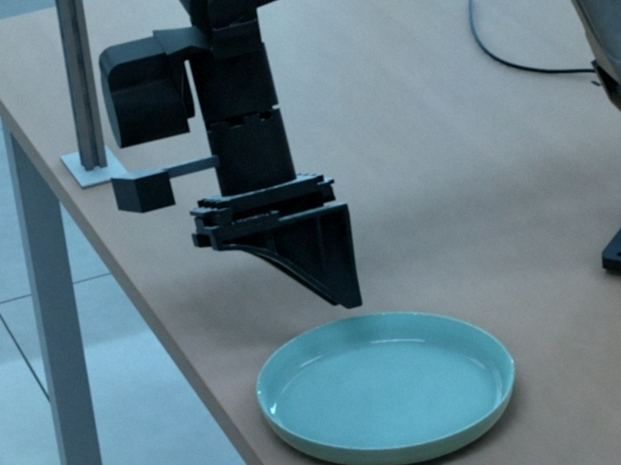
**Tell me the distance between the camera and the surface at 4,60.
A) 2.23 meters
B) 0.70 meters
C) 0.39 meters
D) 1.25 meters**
A

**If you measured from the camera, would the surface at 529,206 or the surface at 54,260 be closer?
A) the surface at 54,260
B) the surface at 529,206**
B

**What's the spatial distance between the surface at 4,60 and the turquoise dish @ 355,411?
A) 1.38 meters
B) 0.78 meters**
B

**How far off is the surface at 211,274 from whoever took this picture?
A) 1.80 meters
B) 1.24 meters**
A

